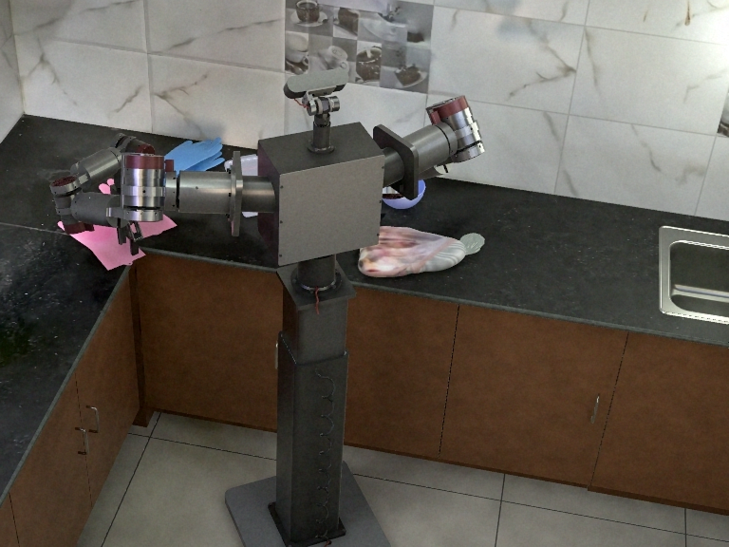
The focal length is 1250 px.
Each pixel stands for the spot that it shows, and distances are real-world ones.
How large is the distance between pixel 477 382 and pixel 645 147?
2.940 feet

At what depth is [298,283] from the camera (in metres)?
3.296

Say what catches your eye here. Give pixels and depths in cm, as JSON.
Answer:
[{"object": "blue rubber glove", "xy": [194, 153], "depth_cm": 408.5}]

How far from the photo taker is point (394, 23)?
3785 mm

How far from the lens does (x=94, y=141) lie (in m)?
4.152

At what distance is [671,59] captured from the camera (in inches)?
145.12

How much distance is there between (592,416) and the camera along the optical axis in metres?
3.824

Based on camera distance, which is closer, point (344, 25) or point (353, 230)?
point (353, 230)

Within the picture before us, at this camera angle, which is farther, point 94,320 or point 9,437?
point 94,320

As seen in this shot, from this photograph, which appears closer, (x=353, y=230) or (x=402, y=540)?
(x=353, y=230)

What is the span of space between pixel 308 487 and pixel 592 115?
1.426 metres

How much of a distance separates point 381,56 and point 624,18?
74.3 centimetres

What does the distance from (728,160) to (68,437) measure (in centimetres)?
214.5

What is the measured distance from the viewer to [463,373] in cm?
386.0

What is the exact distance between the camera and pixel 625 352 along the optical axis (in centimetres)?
368.8

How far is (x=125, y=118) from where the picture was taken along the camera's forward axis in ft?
13.743

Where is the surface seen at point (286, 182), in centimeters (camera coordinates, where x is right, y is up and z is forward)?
(-18.7, 21.6, 297.9)

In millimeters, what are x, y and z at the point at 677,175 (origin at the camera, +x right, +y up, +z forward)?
(982, 308, 3922)
